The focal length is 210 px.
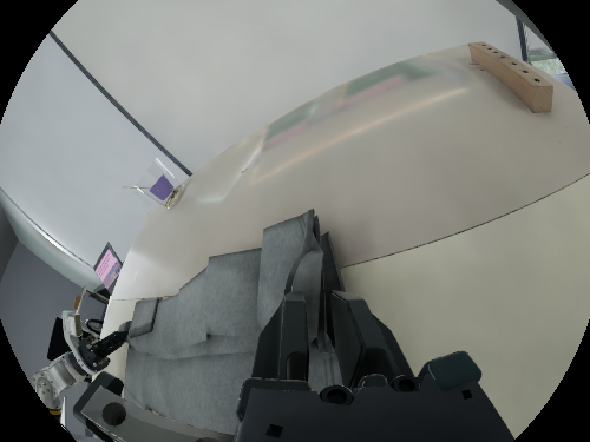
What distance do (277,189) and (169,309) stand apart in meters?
0.21

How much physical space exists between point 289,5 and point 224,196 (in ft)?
1.70

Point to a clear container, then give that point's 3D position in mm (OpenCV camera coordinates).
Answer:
(153, 177), at (-361, -112, 458)

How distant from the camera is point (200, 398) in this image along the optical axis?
131 mm

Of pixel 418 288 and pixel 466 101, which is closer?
pixel 418 288

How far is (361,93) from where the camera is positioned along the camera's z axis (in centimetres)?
30.2

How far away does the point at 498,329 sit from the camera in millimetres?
68

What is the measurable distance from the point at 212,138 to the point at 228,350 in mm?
694

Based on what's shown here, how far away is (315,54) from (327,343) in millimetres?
630

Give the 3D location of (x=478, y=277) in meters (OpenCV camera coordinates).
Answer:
(0.110, 0.034, 0.092)

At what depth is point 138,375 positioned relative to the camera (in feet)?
0.65

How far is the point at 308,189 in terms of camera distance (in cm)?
22.8

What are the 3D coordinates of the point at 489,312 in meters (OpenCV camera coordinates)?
(0.109, 0.052, 0.077)

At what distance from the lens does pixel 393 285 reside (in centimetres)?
12.3

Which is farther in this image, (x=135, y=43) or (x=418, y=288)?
(x=135, y=43)

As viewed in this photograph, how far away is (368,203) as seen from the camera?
0.17 m

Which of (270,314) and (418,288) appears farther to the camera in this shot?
(270,314)

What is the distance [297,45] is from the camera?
438 millimetres
